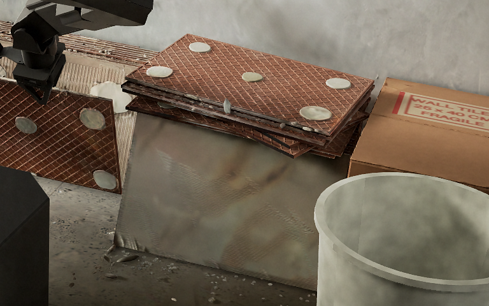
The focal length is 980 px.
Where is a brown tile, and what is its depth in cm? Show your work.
Location: (284, 95)
Edge pixels: (150, 59), (351, 109)
Span in the image = √((351 - 150)² + (109 - 59)²) = 207 px
Real span ≈ 39.6 cm
Depth = focal length × real span / span in the image = 980 × 39.6 / 207 = 187.5 cm
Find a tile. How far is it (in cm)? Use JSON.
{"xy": [186, 122], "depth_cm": 177.1}
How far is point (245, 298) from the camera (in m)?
1.704
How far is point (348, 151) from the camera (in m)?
1.736
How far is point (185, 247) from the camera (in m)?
1.785
